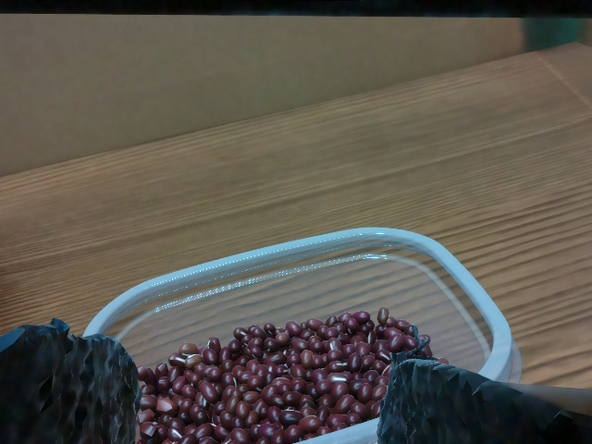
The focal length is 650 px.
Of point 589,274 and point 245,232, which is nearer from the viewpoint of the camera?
point 589,274

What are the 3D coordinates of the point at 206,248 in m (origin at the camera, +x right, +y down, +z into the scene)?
(-0.061, 0.018, 0.440)

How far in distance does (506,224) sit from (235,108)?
0.982 feet

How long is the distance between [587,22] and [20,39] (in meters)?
0.553

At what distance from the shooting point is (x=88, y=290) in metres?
0.414

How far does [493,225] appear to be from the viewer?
423mm

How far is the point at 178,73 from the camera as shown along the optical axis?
0.587 m

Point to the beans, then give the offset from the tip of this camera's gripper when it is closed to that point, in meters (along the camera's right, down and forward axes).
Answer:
(379, 328), offset (0.045, 0.020, 0.198)

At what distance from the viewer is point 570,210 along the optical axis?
0.427 meters

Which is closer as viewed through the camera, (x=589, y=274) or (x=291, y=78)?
(x=589, y=274)

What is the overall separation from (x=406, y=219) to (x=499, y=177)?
0.087 meters

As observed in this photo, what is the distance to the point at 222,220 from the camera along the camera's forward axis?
0.469 m

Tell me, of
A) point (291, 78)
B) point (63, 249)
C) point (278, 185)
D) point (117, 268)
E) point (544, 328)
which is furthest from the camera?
point (291, 78)

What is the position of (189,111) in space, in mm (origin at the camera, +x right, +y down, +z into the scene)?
(-100, -104, 608)

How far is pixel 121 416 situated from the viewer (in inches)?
3.65

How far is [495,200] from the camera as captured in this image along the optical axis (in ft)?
1.471

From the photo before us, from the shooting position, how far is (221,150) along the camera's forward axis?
571mm

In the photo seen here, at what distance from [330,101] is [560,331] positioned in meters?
0.365
